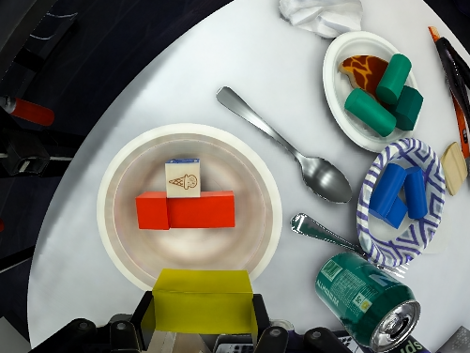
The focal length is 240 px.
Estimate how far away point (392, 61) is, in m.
0.216
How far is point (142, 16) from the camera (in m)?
1.018
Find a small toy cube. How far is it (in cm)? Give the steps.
Pixel: (189, 180)
Endpoints: (166, 178), (199, 178)
Span in pixels = 199 - 166 = 33 px
Actual span: about 2.9 cm
Distance from the camera = focal length * actual span / span in pixels = 240 * 2.9 / 33 = 21.1 cm
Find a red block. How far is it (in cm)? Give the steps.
Pixel: (207, 213)
Endpoints: (169, 211), (234, 208)
Span in pixels = sqrt((234 - 169)^2 + (211 - 208)^2) = 65 px
Actual span: about 5.8 cm
Distance from the camera = focal length * actual span / span in pixels = 240 * 5.8 / 65 = 21.4 cm
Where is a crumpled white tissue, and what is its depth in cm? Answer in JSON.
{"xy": [330, 16], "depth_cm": 23.3}
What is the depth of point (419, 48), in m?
0.251
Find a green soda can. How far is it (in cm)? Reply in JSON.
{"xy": [367, 296], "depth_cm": 14.6}
